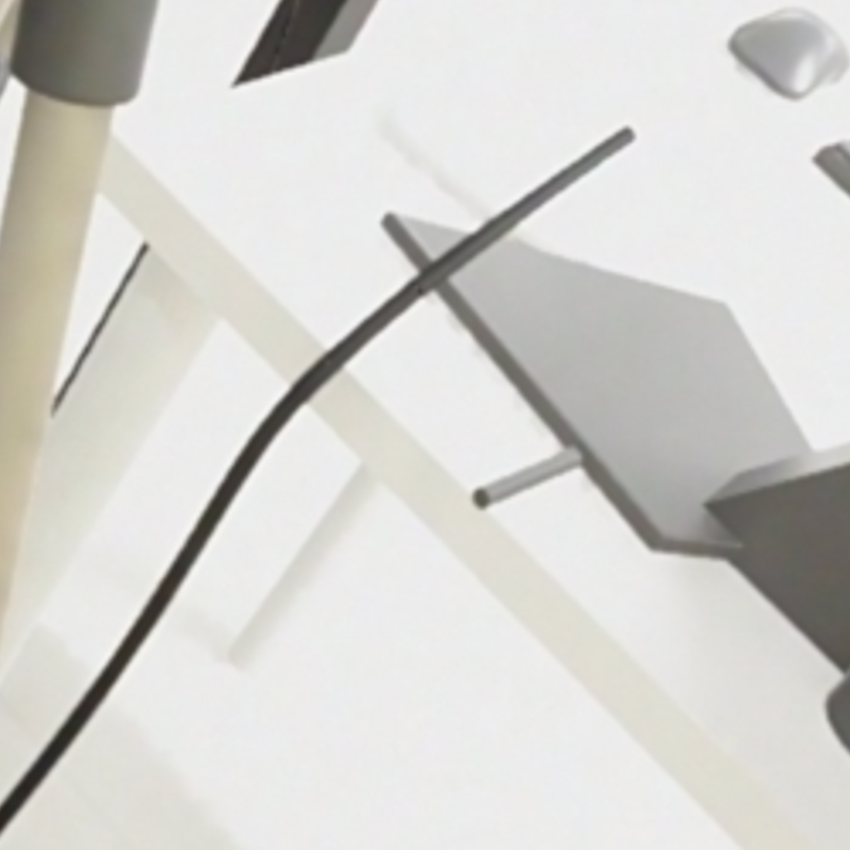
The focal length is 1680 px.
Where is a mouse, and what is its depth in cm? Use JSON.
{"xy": [793, 69], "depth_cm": 97.2}
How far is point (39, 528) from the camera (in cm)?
69.5
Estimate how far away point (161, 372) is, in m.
0.652
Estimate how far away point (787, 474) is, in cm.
59.7
